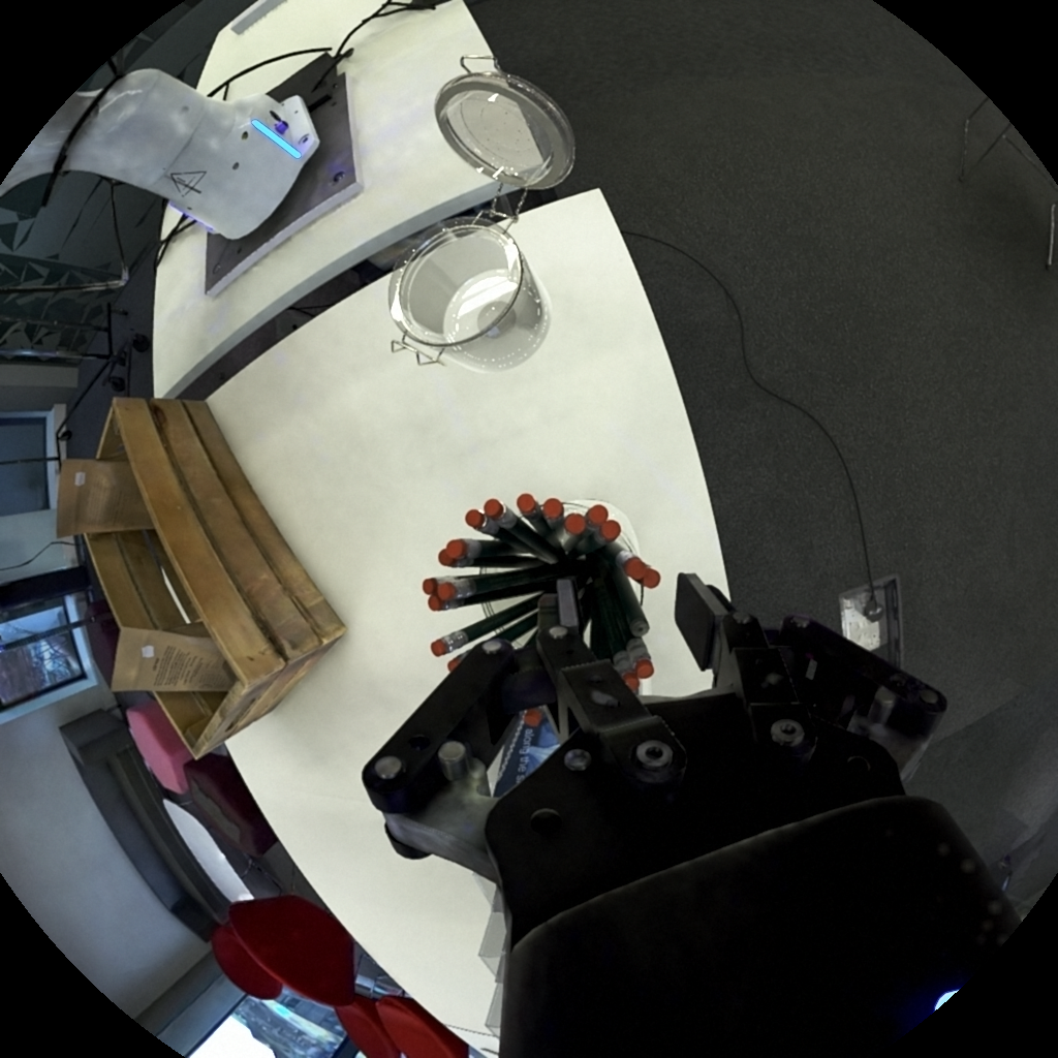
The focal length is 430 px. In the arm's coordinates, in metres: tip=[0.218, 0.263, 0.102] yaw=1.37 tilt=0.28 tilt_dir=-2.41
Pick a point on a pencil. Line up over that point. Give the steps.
Pencil: pixel (631, 599)
Where the gripper would land: (631, 563)
Gap right in the picture: about 0.002 m
Gap up in the picture: about -0.004 m
Picture right, in the arm's axes = (cos(yaw), sin(yaw)) = (cos(1.37), sin(1.37)) = (0.199, 0.980)
Picture up, in the arm's axes = (-sin(yaw), cos(yaw)) = (-0.980, 0.199)
Move = gap right * picture right + gap up * picture up = 0.002 * (0.199, 0.980) + (-0.004) * (-0.980, 0.199) = (0.004, 0.001) m
Target = tip + move = (0.218, 0.263) + (0.004, 0.001) = (0.222, 0.264) m
Distance to move = sqrt(0.004^2 + 0.001^2) = 0.004 m
Lined up already (within 0.02 m)? 0.004 < 0.02, so yes
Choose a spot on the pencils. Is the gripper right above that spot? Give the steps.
Pencils: pixel (501, 619)
Where the gripper would land: (631, 563)
Gap right in the picture: about -0.060 m
Gap up in the picture: about -0.017 m
Picture right, in the arm's axes = (cos(yaw), sin(yaw)) = (cos(1.37), sin(1.37)) = (0.199, 0.980)
Picture up, in the arm's axes = (-sin(yaw), cos(yaw)) = (-0.980, 0.199)
Move = gap right * picture right + gap up * picture up = -0.060 * (0.199, 0.980) + (-0.017) * (-0.980, 0.199) = (0.005, -0.062) m
Target = tip + move = (0.218, 0.263) + (0.005, -0.062) = (0.223, 0.201) m
Distance to move = sqrt(0.005^2 + (-0.062)^2) = 0.062 m
Lined up (within 0.02 m)? 0.062 >= 0.02, so no
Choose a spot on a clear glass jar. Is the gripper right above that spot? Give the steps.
Clear glass jar: pixel (485, 299)
Where the gripper would land: (631, 563)
Gap right in the picture: about -0.108 m
Gap up in the picture: about 0.199 m
Picture right, in the arm's axes = (cos(yaw), sin(yaw)) = (cos(1.37), sin(1.37)) = (0.199, 0.980)
Picture up, in the arm's axes = (-sin(yaw), cos(yaw)) = (-0.980, 0.199)
Move = gap right * picture right + gap up * picture up = -0.108 * (0.199, 0.980) + 0.199 * (-0.980, 0.199) = (-0.217, -0.066) m
Target = tip + move = (0.218, 0.263) + (-0.217, -0.066) = (0.001, 0.197) m
Distance to move = sqrt((-0.217)^2 + (-0.066)^2) = 0.227 m
Lined up (within 0.02 m)? 0.227 >= 0.02, so no
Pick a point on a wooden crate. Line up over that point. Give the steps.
Wooden crate: pixel (206, 546)
Where the gripper would land: (631, 563)
Gap right in the picture: about -0.367 m
Gap up in the picture: about 0.011 m
Picture right, in the arm's axes = (cos(yaw), sin(yaw)) = (cos(1.37), sin(1.37)) = (0.199, 0.980)
Picture up, in the arm's axes = (-sin(yaw), cos(yaw)) = (-0.980, 0.199)
Move = gap right * picture right + gap up * picture up = -0.367 * (0.199, 0.980) + 0.011 * (-0.980, 0.199) = (-0.084, -0.357) m
Target = tip + move = (0.218, 0.263) + (-0.084, -0.357) = (0.134, -0.094) m
Distance to move = sqrt((-0.084)^2 + (-0.357)^2) = 0.367 m
Lined up already (within 0.02 m)? 0.367 >= 0.02, so no
